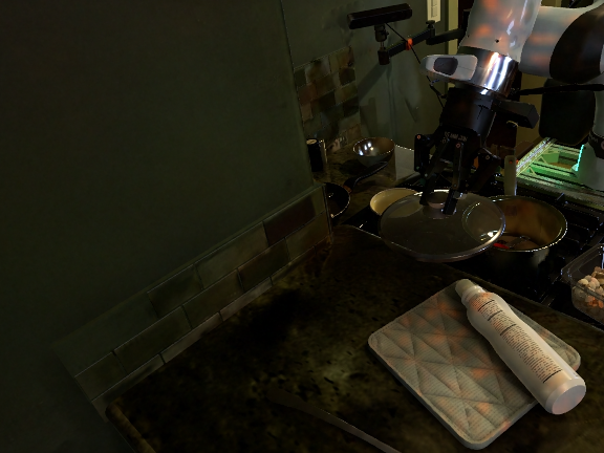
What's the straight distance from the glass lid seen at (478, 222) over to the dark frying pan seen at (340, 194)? ~615 mm
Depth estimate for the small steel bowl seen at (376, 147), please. ~1450 mm
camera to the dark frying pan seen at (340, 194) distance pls ~1279 mm
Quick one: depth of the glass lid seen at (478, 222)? ~690 mm
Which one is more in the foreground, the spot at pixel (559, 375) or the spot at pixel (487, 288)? The spot at pixel (559, 375)
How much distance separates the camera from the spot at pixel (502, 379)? ~558 mm
